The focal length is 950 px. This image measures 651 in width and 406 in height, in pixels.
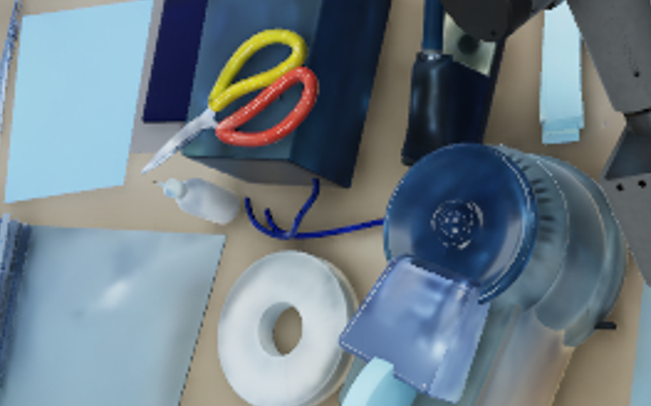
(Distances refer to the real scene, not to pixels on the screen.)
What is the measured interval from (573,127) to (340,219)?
251mm

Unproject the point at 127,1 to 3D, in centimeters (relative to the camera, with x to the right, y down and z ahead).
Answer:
(-23.9, -24.5, 119.5)

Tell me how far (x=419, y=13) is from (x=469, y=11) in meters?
0.431

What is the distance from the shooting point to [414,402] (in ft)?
2.361

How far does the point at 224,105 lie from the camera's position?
913 millimetres

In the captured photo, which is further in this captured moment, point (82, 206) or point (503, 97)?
point (82, 206)

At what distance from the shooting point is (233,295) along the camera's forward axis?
37.99 inches

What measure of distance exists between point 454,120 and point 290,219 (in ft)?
0.718

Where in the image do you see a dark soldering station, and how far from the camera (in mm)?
(330, 152), 912 mm

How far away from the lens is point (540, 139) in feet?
2.767

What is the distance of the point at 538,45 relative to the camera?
86.7 cm

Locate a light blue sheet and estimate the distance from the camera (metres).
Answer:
(73, 100), 1.205 metres

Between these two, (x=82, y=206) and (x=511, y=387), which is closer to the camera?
(x=511, y=387)

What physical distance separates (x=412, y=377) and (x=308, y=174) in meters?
0.291

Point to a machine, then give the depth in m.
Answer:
(518,266), 0.666 m

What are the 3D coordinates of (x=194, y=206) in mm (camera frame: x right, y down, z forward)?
(-131, 4, 974)

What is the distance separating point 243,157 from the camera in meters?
0.894

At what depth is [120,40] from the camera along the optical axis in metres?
1.182

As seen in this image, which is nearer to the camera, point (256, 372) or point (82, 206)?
point (256, 372)

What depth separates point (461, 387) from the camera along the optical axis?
0.693 m
